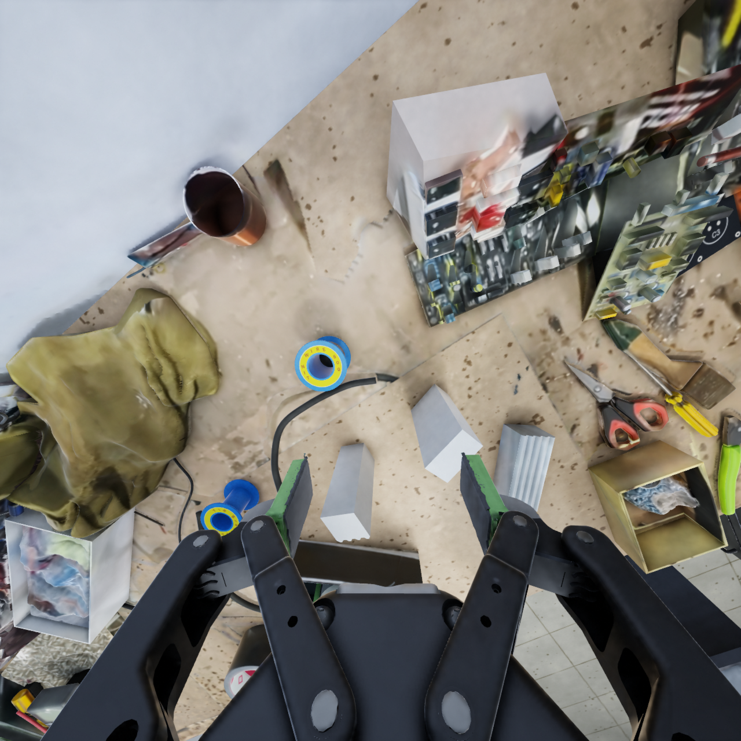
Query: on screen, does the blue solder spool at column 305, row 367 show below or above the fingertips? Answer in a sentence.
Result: In the image, the blue solder spool at column 305, row 367 is above the fingertips.
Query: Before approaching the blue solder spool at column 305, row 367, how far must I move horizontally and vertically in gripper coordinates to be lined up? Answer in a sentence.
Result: Aligning the claw with the blue solder spool at column 305, row 367 in the end effector's frame takes 7.4 centimetres to the left and 1.8 centimetres up.
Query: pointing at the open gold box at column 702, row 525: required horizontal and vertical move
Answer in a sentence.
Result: To line the gripper up with the open gold box at column 702, row 525, it should move 36.5 centimetres to the right and 16.6 centimetres down.
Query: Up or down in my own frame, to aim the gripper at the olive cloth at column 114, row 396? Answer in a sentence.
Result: To aim directly at the olive cloth at column 114, row 396, the end effector must shift, in its own frame, down.
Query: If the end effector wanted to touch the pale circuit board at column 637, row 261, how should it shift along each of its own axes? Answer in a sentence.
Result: Reaching the pale circuit board at column 637, row 261 means the fingers travel 20.6 centimetres to the right, 11.2 centimetres up and 11.2 centimetres forward.
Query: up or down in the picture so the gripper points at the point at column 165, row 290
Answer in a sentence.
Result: In the camera picture, the jaws need to travel toward the point at column 165, row 290 by going up.
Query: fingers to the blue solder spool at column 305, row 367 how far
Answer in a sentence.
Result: From the end effector fingertips to the blue solder spool at column 305, row 367 it is 13.4 centimetres.
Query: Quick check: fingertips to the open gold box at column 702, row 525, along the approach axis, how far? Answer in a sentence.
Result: The gripper's remaining advance to be level with the open gold box at column 702, row 525 is 11.3 centimetres.
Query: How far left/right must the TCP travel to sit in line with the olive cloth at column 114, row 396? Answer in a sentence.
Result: Relative to the jaws, the side-to-side position of the olive cloth is 27.9 centimetres to the left.
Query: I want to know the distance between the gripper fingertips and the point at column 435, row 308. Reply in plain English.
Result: Distance from the fingertips to the point at column 435, row 308: 17.5 centimetres.
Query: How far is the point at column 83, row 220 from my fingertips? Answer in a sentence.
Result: Measured from the fingertips, the point at column 83, row 220 is 28.7 centimetres away.
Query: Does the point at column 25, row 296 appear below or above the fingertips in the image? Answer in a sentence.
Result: The point at column 25, row 296 appears above the fingertips in the image.
